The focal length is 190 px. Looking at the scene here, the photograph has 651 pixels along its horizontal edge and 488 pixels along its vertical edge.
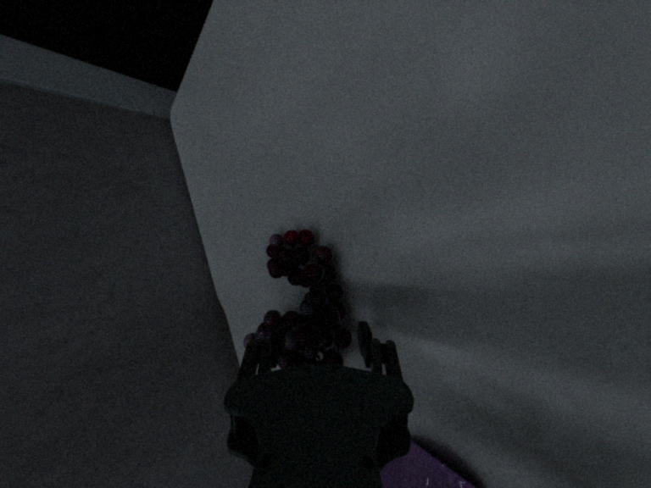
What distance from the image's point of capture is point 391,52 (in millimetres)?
126

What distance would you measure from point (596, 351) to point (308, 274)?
0.544 ft

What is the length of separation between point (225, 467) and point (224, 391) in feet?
0.53

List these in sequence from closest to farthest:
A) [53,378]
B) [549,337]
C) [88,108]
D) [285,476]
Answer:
1. [285,476]
2. [549,337]
3. [53,378]
4. [88,108]

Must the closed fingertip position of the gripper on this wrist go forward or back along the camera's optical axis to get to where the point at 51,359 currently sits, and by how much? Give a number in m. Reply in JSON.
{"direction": "forward", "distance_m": 0.119}

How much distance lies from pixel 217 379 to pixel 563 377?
0.55 meters

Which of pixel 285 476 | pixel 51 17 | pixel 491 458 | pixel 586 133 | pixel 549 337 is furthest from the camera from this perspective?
pixel 51 17

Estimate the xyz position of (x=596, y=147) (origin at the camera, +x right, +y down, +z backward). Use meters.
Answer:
(0.119, -0.042, -0.085)

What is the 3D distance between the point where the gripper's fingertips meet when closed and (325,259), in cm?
6.3

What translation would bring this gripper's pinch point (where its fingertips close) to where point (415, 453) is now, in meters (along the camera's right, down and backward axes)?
(0.081, 0.105, -0.004)

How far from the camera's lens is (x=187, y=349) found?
39.8 centimetres

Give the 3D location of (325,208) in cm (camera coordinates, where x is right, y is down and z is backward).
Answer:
(0.0, -3.4, -18.7)

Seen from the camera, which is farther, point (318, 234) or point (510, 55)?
point (318, 234)

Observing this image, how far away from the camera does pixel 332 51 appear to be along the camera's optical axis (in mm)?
151

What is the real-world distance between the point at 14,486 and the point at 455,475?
53.6 cm

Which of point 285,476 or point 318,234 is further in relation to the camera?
point 318,234

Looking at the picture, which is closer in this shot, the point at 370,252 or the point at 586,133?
the point at 586,133

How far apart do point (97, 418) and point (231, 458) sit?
293 mm

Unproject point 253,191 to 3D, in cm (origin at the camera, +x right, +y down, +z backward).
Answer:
(-9.7, -7.1, -26.0)

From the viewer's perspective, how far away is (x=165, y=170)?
0.39 metres

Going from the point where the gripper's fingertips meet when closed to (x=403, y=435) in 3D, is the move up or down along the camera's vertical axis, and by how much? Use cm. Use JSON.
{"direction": "down", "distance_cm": 1.7}

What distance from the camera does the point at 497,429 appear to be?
132 mm

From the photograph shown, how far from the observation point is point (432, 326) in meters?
0.15

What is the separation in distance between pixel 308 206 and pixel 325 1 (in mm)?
157

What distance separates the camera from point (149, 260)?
0.37 metres

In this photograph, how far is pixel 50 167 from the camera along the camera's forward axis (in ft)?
0.96

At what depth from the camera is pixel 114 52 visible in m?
0.41
